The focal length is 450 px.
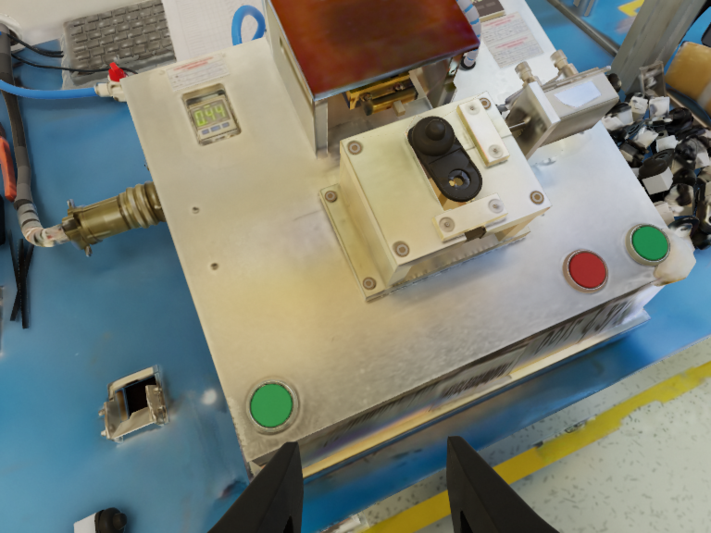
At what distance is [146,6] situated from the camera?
0.651 meters

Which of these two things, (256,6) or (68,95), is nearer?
(68,95)

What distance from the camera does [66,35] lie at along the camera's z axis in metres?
0.629

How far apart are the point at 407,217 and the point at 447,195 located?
0.98 inches

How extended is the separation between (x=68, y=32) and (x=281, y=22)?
21.61 inches

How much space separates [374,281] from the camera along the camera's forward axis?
28.6 cm

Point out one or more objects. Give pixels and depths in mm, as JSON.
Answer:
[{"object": "black component", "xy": [437, 155], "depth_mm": 250}, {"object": "blue air hose", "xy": [78, 92], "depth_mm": 563}, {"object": "metal machine", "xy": [396, 181], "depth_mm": 249}]

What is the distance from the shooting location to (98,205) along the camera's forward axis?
0.406 meters

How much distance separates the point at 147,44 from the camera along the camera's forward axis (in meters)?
0.610

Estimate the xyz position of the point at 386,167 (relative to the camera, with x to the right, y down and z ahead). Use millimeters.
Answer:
(17, -55, 251)

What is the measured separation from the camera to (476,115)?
0.258 meters

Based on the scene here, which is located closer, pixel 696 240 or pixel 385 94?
pixel 385 94

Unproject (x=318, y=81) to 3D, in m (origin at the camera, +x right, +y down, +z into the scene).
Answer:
(-0.021, -0.103, 0.251)

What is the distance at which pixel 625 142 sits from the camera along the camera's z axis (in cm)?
49.5

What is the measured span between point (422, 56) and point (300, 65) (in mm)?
70

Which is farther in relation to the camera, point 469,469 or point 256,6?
point 256,6

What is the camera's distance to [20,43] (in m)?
0.616

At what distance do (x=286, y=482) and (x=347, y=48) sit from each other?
0.786 feet
